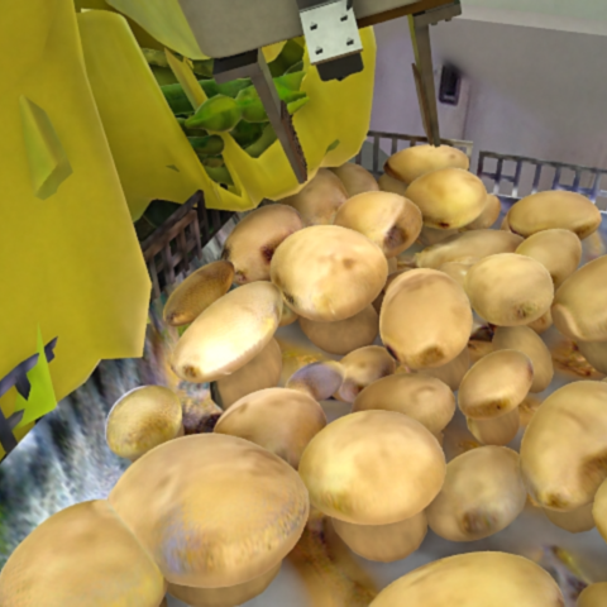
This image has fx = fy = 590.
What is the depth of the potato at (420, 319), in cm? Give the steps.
Actual size: about 6.8 cm
Opposite edges: (379, 319), (472, 319)
Apparent size = 472 - 379 = 93 px
Depth = focal length * actual size / apparent size = 590 * 6.8 / 93 = 43.1 cm
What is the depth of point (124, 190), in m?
0.507
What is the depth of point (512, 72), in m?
1.418
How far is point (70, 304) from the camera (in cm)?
35.8
